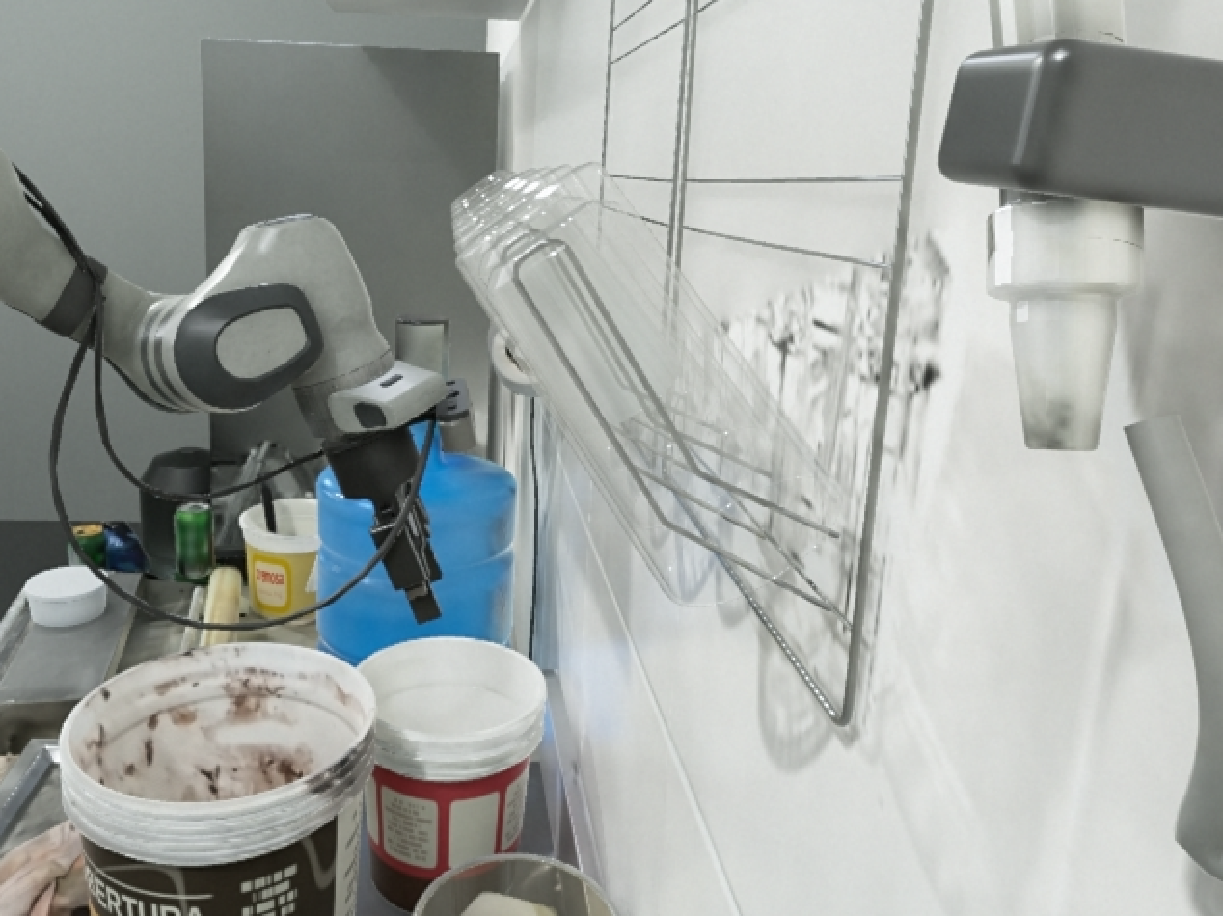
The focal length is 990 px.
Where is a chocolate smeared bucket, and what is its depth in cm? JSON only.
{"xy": [172, 791], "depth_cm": 87.2}
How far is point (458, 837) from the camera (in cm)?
84.9
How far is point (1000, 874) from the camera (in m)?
0.240
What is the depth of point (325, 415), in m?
0.799
